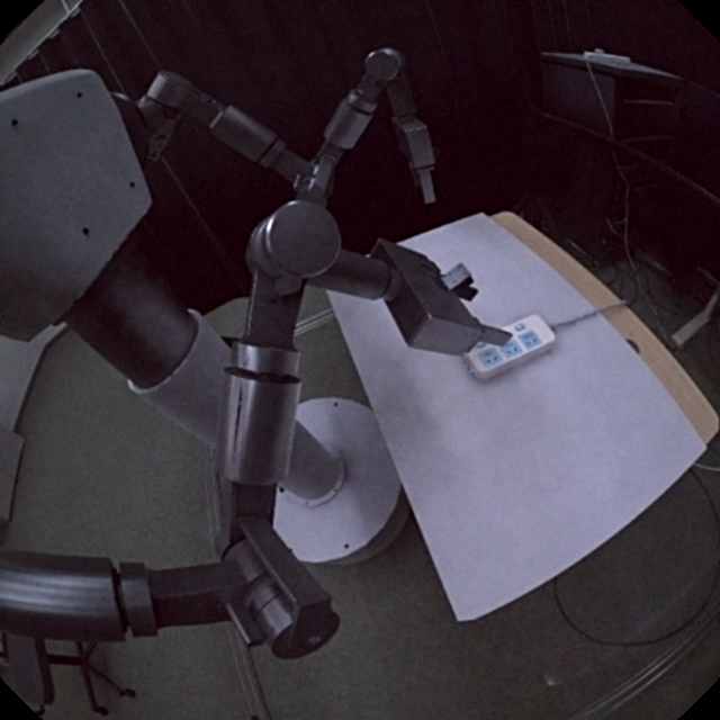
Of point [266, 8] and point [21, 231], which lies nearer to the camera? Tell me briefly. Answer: Point [21, 231] is closest.
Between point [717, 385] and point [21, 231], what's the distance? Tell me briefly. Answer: It comes to 196.1 centimeters.
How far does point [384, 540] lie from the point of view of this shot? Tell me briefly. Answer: Somewhere near 84.7 centimeters.
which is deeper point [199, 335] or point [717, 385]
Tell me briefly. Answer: Point [717, 385] is further away.
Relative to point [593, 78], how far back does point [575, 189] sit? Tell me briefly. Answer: It's 53.0 centimeters farther away.
